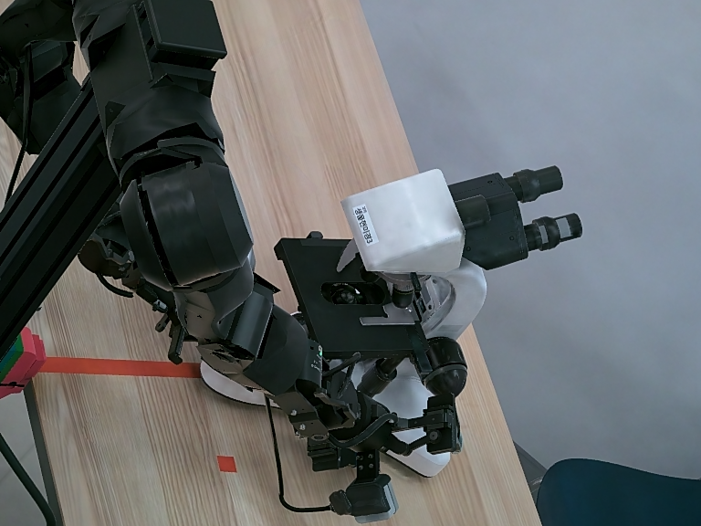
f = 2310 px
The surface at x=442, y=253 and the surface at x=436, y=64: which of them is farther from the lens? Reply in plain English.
The surface at x=436, y=64 is further.
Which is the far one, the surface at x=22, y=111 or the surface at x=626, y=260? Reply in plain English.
It's the surface at x=626, y=260.
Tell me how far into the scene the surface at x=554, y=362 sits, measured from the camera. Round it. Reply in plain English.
About 3.5 m from the camera.
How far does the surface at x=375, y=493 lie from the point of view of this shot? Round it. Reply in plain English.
Looks like 2.4 m.
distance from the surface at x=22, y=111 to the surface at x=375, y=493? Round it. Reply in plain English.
0.5 m
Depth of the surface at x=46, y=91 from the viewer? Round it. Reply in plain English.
Roughly 2.3 m.
